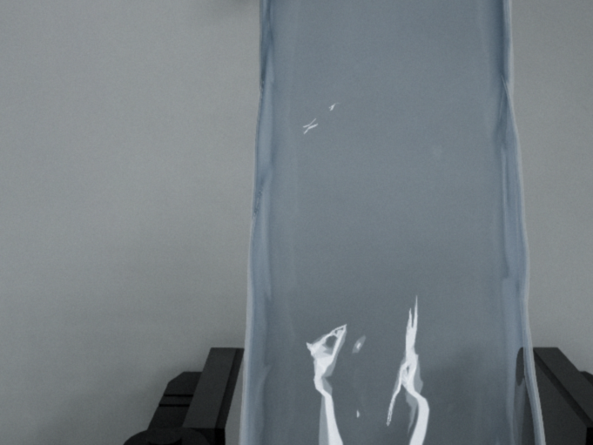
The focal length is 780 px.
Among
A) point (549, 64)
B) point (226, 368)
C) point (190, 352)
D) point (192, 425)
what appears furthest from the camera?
point (549, 64)

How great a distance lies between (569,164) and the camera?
0.198m

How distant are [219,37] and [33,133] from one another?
0.180 feet

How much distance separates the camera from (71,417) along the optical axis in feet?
0.592

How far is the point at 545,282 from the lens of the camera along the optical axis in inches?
7.46

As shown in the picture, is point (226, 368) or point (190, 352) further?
point (190, 352)

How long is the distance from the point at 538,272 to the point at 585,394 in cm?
6.3

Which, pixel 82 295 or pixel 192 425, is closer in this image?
pixel 192 425

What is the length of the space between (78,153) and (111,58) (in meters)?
0.028

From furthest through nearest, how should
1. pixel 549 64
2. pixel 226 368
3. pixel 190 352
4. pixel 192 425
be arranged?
pixel 549 64, pixel 190 352, pixel 226 368, pixel 192 425

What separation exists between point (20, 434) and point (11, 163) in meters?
0.067

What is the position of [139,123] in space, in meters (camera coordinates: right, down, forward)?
(-0.041, -0.026, 0.202)

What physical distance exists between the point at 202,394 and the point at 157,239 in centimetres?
7.0

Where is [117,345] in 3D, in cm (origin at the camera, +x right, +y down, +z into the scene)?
(-4.2, 2.9, 18.5)

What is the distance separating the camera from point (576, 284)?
18.9 centimetres

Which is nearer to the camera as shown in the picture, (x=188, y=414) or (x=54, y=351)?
(x=188, y=414)

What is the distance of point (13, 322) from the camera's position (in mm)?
187

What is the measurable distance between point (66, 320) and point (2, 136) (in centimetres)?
5.2

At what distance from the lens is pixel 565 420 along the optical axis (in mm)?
128

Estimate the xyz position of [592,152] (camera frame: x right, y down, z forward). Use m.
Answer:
(0.076, -0.018, 0.199)

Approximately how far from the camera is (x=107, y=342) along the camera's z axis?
0.609 feet

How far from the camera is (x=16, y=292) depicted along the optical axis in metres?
0.189

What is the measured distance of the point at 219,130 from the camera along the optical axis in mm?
202
